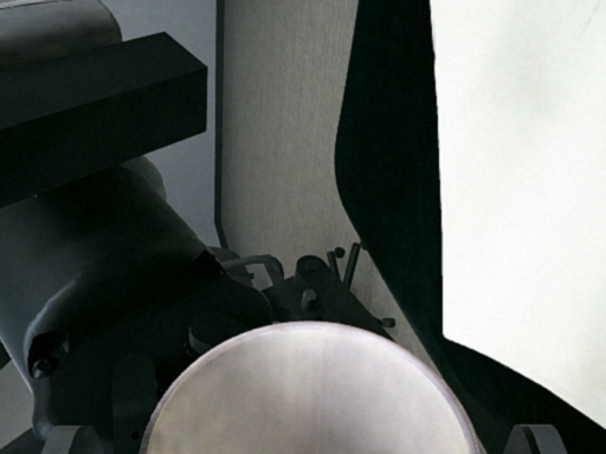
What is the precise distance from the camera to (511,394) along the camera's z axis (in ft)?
1.231

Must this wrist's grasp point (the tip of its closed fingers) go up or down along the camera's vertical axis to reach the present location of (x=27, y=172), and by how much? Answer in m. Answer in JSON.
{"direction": "up", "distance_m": 0.058}

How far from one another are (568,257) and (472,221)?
0.287 feet

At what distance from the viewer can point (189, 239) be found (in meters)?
0.190

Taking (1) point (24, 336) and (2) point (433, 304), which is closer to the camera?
(1) point (24, 336)

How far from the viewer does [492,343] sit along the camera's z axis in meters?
0.380

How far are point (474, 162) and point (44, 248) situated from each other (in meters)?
0.293

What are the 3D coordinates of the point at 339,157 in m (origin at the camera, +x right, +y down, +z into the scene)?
(0.043, -0.082, 0.651)

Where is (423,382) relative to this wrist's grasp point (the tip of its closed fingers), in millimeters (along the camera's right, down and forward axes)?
(30, -4, 16)

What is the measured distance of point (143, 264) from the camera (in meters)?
0.174

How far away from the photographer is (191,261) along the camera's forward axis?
192 mm

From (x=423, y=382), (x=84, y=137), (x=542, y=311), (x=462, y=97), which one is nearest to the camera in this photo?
(x=423, y=382)

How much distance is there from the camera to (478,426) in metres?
0.417

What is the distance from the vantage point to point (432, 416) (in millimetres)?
137

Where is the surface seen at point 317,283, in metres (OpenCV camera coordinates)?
(0.005, 0.021, 0.204)

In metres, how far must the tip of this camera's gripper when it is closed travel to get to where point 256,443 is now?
0.051

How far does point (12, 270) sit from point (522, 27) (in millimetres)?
295

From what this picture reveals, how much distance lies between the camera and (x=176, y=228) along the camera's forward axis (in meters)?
0.189

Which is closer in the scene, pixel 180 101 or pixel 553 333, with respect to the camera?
pixel 180 101

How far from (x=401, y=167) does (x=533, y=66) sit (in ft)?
0.629

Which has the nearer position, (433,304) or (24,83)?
(24,83)

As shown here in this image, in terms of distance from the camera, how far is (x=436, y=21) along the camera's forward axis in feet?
1.335

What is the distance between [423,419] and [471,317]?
274 millimetres

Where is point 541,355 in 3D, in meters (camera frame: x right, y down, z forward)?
(0.145, 0.078, 0.336)

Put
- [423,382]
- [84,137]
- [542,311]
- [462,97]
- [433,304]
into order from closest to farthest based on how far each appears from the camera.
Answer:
[423,382], [84,137], [542,311], [462,97], [433,304]

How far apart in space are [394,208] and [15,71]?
0.402 m

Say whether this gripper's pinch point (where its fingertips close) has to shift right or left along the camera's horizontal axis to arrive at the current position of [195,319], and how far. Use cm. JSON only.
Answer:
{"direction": "left", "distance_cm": 3.5}
